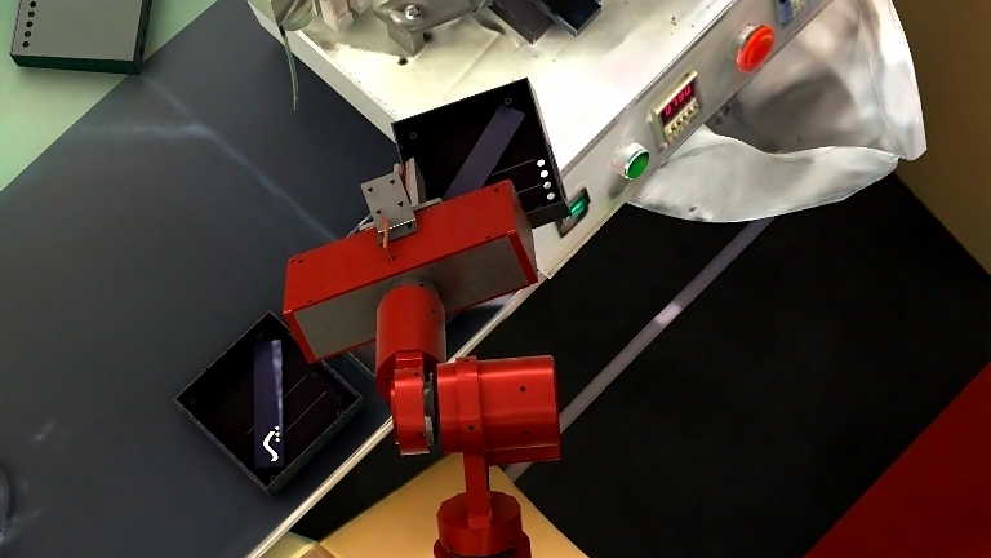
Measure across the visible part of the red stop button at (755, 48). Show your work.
Physical span ≈ 4.1 cm
Endpoints: (744, 72), (767, 25)
Span in the image = √((767 − 744)² + (72 − 25)²) = 52 px
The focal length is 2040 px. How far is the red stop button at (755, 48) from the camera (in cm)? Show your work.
Distance = focal length × physical span ÷ span in the image = 2040 × 4.1 ÷ 52 = 160.8 cm
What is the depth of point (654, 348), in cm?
243.3
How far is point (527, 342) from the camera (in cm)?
244.1
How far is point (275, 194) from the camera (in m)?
1.704
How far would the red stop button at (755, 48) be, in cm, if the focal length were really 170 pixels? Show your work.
Distance = focal length × physical span ÷ span in the image = 170 × 4.1 ÷ 52 = 13.4 cm
